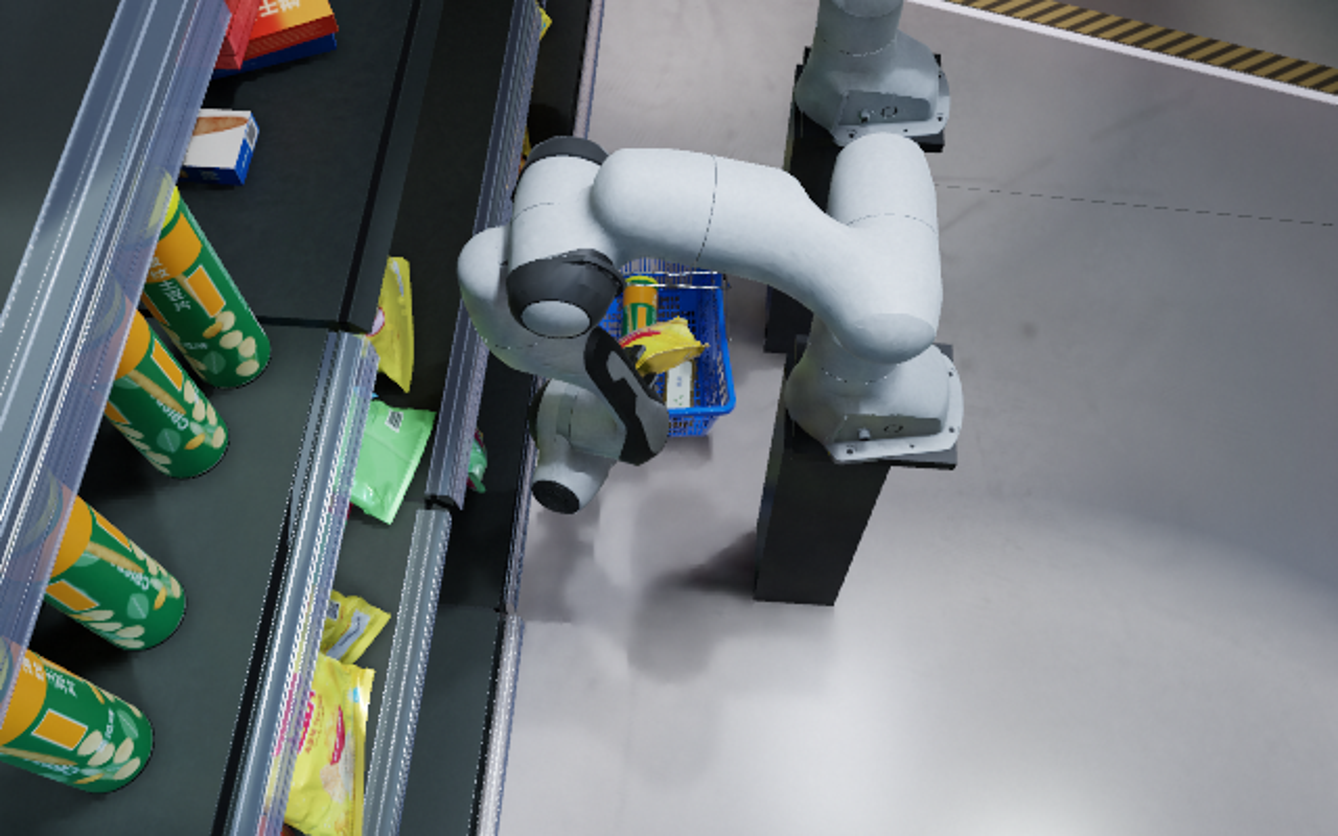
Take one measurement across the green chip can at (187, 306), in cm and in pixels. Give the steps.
Actual span: about 6.5 cm
Edge pixels: (160, 324), (231, 280)
Apparent span = sqrt((231 - 160)^2 + (324 - 280)^2) = 84 px
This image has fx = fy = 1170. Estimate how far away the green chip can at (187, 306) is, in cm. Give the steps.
Depth = focal length * actual span / apparent span = 1170 * 6.5 / 84 = 90.5 cm
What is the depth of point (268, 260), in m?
1.094
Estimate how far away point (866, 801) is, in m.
1.894
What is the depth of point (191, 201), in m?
1.124
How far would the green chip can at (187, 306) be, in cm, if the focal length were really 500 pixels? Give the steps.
Depth = focal length * actual span / apparent span = 500 * 6.5 / 84 = 38.7 cm
